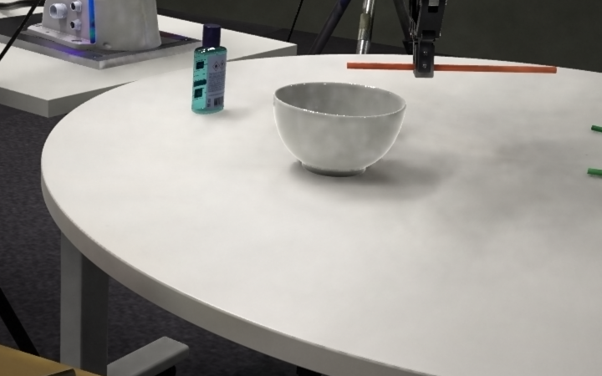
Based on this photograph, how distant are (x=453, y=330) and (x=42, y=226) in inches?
89.09

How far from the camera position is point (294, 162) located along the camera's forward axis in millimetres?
1273

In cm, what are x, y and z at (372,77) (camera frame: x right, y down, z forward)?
(11.2, -17.4, 171.8)

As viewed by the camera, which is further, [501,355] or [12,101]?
[12,101]

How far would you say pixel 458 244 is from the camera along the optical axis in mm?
1063

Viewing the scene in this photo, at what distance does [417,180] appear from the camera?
4.071 feet

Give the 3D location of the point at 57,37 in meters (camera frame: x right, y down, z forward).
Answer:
(-0.385, -0.239, 1.738)

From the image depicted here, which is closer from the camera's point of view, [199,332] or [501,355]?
[501,355]

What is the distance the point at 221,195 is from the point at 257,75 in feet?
1.822

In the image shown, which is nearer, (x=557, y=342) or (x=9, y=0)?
(x=557, y=342)

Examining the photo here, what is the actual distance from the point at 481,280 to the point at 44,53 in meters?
0.960

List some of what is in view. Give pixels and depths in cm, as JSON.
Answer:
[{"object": "white bowl", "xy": [318, 124], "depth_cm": 117.6}, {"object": "orange straw", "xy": [436, 67], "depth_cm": 125.4}, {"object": "blue-green bottle", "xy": [212, 83], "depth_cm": 143.1}]

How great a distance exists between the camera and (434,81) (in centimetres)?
172.2

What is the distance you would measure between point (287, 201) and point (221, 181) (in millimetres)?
88

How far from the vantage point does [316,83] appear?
51.37 inches

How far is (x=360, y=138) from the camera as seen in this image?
1182 mm

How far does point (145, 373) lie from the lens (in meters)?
2.102

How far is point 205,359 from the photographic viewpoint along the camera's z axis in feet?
7.690
